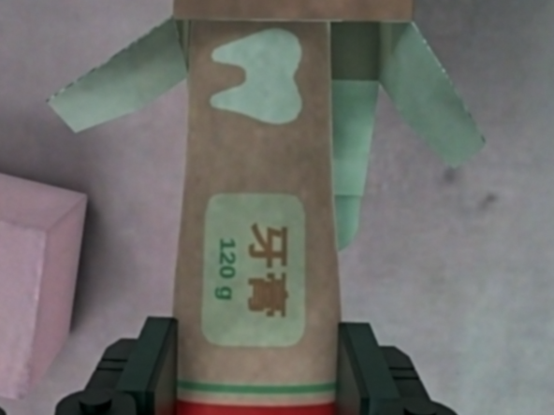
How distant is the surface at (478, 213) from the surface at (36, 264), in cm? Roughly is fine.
I'd say 19 cm.

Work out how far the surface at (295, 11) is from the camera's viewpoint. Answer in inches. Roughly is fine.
I'd estimate 5 in.

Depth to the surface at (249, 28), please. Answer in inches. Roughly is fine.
6 in or so.

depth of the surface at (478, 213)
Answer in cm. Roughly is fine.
The surface at (478, 213) sits about 33 cm away.

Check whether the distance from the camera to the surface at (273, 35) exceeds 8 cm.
yes

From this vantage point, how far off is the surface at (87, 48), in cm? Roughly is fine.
Approximately 31 cm.

